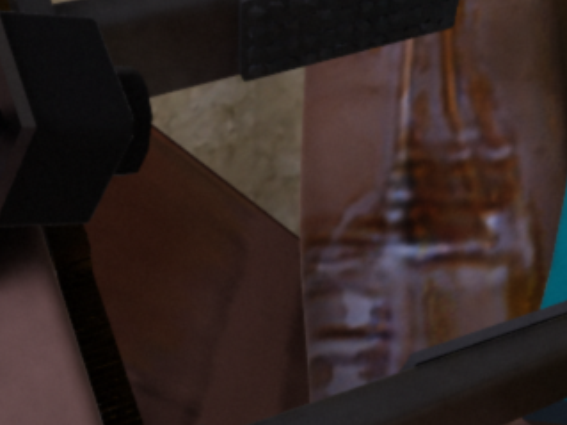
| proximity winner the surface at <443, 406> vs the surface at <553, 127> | surface at <443, 406> |
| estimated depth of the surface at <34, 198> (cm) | 18.4 |
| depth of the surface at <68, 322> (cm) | 19.4 |
